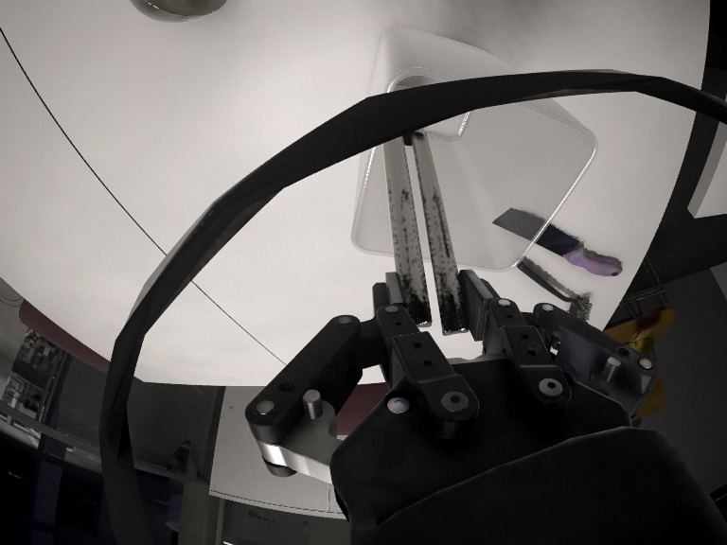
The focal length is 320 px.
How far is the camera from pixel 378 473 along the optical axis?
0.196ft

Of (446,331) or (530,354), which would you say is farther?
(446,331)

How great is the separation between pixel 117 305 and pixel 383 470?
2.408ft

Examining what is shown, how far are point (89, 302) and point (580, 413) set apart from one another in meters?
0.85

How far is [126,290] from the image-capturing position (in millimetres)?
512

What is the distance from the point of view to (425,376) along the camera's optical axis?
0.08 metres

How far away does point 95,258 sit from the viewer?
0.44 m

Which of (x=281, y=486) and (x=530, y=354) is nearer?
(x=530, y=354)

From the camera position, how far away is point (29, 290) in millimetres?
547

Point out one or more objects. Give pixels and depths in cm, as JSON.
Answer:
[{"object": "purple handled utensil", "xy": [568, 245], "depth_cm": 38.7}]

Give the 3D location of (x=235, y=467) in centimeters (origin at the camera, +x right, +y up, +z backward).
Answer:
(-74.1, -112.9, -152.2)

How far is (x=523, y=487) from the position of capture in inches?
1.24

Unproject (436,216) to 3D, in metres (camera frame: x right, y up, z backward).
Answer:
(0.042, 0.032, -0.177)

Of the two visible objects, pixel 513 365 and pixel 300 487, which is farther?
pixel 300 487

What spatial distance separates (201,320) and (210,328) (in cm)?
3.4

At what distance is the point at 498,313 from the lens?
0.12 metres

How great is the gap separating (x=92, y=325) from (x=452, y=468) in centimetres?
98.1

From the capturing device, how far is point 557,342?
58.5 centimetres
